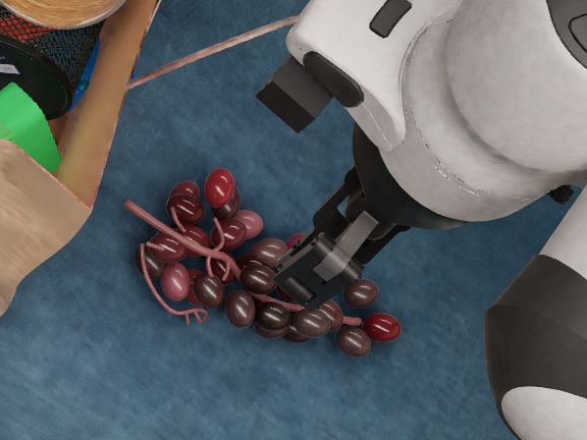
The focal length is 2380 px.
Tell me how far it is between pixel (x=224, y=334) and the dark red grapes at (x=237, y=304).
Answer: It's about 4.0 centimeters.
Tell me how far it is between pixel (x=529, y=304) and pixel (x=414, y=150).
Answer: It's about 11.9 centimeters.
Tell me how far it is between pixel (x=187, y=296) and pixel (x=418, y=200).
Answer: It's about 33.2 centimeters.
Tell me how far it is between pixel (x=509, y=333) and pixel (x=116, y=55).
Answer: It's about 36.4 centimeters.
Guess how far the dark red grapes at (x=237, y=304) is from the lens.
Answer: It's about 131.1 centimeters away.
